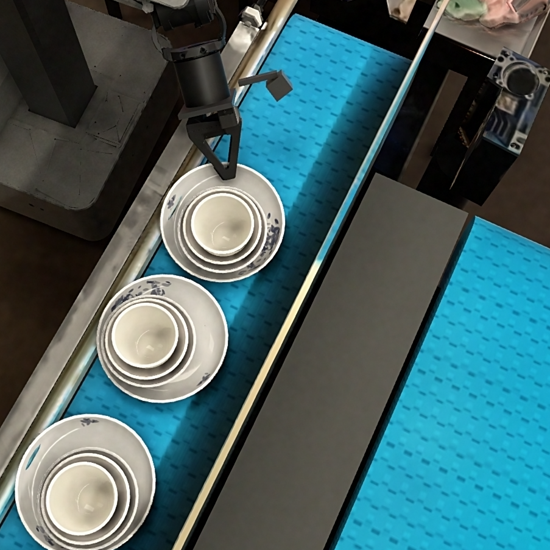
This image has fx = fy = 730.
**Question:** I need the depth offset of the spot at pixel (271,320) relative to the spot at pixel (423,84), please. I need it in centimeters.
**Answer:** around -39.0 cm

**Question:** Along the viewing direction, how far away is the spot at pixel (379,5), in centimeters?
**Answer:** around 118.0 cm

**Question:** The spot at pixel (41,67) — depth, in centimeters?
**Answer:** around 147.4 cm

